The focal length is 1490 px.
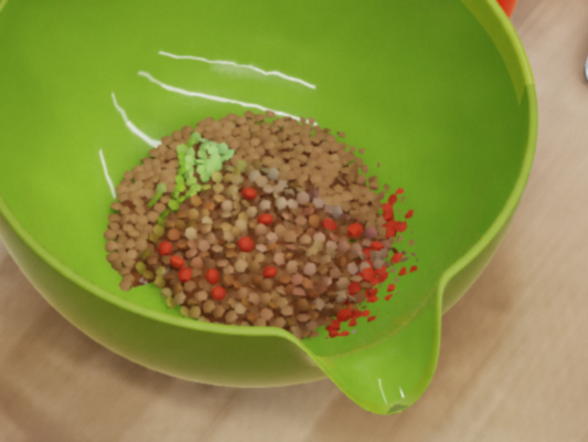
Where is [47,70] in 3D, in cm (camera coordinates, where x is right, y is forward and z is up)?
(-8.9, 53.8, 5.4)

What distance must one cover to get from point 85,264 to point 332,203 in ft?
0.309

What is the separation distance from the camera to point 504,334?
54.3 centimetres

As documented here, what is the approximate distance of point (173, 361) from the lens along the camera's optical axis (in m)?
0.453

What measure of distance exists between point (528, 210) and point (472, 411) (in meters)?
0.091

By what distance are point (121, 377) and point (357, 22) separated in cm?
16.1

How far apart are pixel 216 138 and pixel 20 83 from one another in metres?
0.082

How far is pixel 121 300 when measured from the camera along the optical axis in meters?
0.436

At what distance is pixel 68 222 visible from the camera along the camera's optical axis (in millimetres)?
534

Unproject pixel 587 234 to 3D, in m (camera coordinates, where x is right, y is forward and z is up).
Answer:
(0.112, 0.570, -0.005)

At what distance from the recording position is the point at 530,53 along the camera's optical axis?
620 mm

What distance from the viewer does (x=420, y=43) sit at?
55.3cm

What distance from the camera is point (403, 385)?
1.453ft

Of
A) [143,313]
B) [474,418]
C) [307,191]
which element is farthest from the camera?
[307,191]

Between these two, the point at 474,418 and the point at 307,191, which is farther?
the point at 307,191

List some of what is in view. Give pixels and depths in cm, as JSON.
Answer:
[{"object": "green bowl", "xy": [49, 72], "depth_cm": 53.9}]

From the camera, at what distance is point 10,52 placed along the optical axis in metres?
0.515

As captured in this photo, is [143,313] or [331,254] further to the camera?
[331,254]
